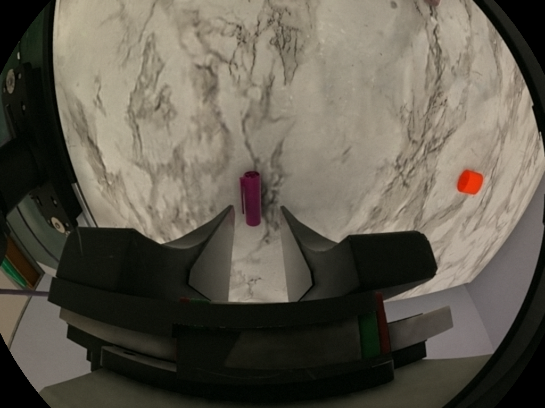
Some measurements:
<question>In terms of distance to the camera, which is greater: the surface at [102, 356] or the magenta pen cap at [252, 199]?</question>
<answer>magenta pen cap at [252, 199]</answer>
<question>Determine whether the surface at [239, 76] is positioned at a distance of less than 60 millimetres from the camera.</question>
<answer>no</answer>
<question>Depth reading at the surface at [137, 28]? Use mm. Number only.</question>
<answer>82</answer>
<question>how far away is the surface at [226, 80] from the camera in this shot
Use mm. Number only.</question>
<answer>113</answer>
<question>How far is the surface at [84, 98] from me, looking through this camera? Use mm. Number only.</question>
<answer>104</answer>
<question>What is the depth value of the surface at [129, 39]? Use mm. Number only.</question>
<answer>86</answer>
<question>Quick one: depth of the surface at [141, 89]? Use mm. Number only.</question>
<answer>110</answer>
